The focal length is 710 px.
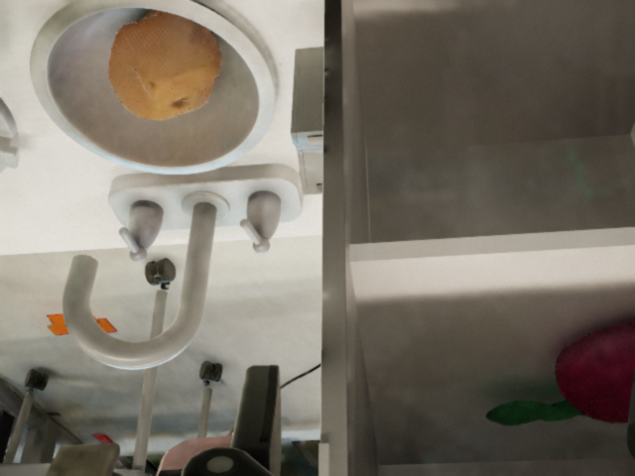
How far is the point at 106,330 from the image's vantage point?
1.698 meters

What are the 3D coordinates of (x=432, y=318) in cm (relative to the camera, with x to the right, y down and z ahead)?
(5.4, 3.8, 33.5)

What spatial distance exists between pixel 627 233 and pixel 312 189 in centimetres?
16.0

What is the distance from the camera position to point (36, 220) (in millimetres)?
629

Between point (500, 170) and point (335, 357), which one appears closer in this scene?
point (335, 357)

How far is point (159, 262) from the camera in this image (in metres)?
1.441

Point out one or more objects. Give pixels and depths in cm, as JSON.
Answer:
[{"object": "pink beet plushie", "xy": [586, 373], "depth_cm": 33.2}, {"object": "brown plushie", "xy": [160, 87], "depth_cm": 47.6}, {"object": "tap knob", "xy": [262, 213], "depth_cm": 55.8}, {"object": "tap spout", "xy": [93, 339], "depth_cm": 48.6}]

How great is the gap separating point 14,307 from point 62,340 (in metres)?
0.167

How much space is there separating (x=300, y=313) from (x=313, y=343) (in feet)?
0.478

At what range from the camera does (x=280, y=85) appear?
0.503 m

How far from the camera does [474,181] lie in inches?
25.09

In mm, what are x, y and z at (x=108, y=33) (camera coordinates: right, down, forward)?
(-150, -147, 513)

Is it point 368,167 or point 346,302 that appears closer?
point 346,302

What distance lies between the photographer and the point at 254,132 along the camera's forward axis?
0.518m

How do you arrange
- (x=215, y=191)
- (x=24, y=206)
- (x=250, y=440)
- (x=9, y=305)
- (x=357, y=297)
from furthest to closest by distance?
(x=9, y=305), (x=24, y=206), (x=215, y=191), (x=357, y=297), (x=250, y=440)

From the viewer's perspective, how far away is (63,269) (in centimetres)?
149.0

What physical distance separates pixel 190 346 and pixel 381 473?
4.342ft

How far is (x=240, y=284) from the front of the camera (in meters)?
1.536
